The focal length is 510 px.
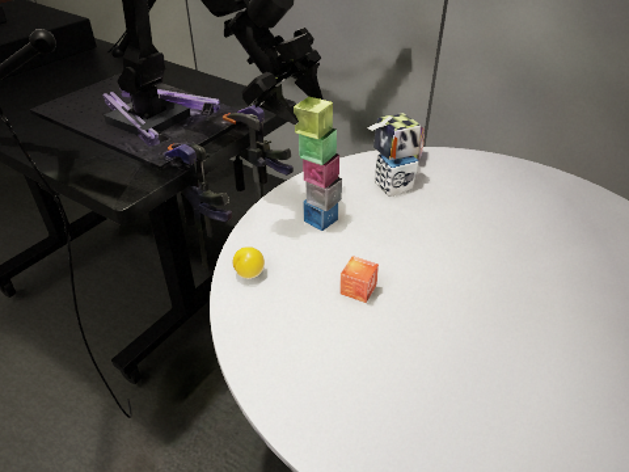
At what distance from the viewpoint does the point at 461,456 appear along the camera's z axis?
0.692 metres

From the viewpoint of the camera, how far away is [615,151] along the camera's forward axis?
160.1cm

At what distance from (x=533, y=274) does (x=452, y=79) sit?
102.6 cm

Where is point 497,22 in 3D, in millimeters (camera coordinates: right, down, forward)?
(583, -679, 1599)

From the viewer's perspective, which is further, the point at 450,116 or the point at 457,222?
the point at 450,116

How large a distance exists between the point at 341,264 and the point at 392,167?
27.4 centimetres

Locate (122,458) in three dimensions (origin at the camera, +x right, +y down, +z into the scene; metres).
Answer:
(-0.547, 0.634, 1.462)

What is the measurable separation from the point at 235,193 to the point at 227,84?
3.498ft

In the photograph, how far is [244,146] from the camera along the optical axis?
1235 mm

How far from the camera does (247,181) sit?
255.8cm

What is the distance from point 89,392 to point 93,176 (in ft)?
2.856

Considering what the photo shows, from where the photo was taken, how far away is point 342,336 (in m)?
0.855

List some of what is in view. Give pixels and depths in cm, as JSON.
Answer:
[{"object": "green block", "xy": [323, 152], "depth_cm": 95.4}, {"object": "pink block", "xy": [325, 180], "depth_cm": 99.4}, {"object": "orange block", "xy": [366, 275], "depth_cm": 89.5}, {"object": "yellow fruit", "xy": [253, 262], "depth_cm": 92.7}, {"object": "yellow-green block", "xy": [320, 116], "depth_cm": 92.3}]

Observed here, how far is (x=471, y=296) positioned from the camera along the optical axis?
0.925 meters

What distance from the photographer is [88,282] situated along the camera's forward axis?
6.610ft

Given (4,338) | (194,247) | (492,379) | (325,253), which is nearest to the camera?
(492,379)

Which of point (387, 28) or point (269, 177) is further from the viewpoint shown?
point (269, 177)

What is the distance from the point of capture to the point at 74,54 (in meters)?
1.586
